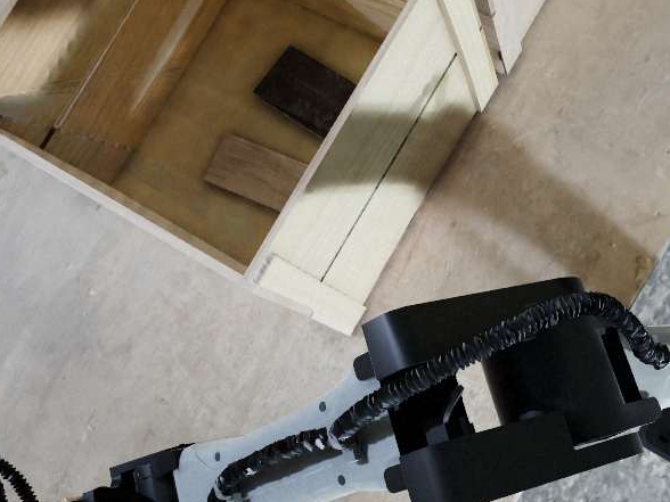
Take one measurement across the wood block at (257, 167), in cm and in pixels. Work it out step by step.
Actual size: about 5.8 cm
Opposite edges: (245, 197), (265, 148)
Size in the image = sqrt((265 - 245)^2 + (197 - 148)^2) = 53 px
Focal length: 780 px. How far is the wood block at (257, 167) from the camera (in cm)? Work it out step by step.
Distance = focal length * actual size / size in the image = 780 * 5.8 / 53 = 85.4 cm
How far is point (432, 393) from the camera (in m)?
0.366
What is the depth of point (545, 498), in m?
1.476
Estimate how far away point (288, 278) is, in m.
0.606
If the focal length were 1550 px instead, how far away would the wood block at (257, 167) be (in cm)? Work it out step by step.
Distance = focal length * actual size / size in the image = 1550 * 5.8 / 53 = 169.6 cm
